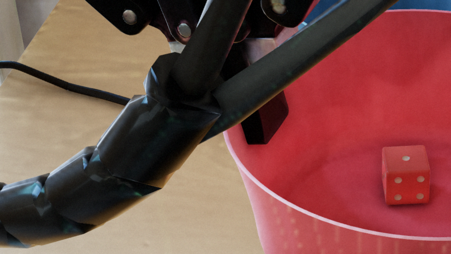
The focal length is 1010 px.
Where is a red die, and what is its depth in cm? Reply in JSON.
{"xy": [401, 168], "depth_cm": 33.0}
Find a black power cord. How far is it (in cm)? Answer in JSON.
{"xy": [94, 91], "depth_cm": 56.4}
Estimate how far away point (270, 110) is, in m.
0.326
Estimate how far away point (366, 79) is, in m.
0.358
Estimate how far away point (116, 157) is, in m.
0.138
